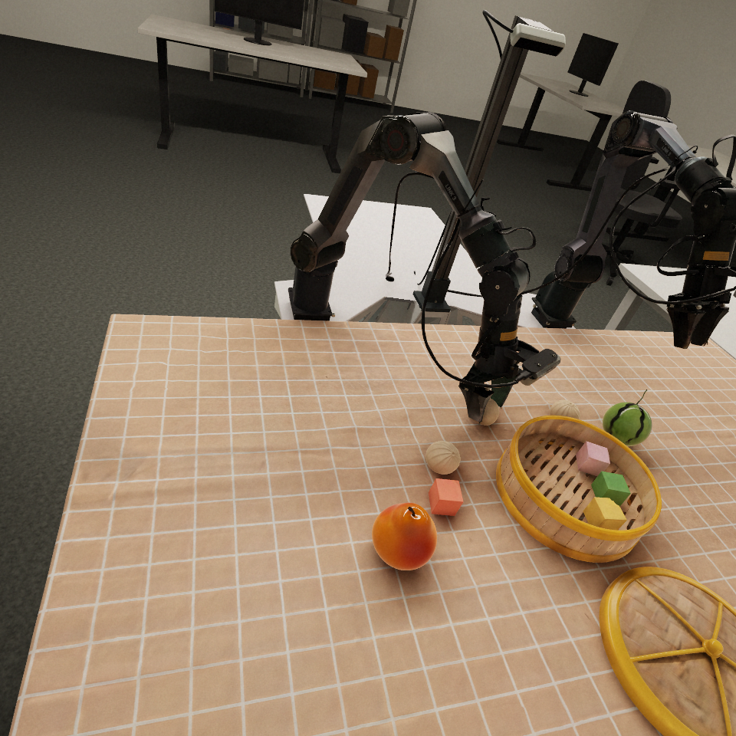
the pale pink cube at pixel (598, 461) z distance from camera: 75.1cm.
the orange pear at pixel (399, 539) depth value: 57.0cm.
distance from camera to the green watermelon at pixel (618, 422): 84.5cm.
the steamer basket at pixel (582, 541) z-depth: 65.7cm.
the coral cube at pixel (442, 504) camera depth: 67.2cm.
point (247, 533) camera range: 60.5cm.
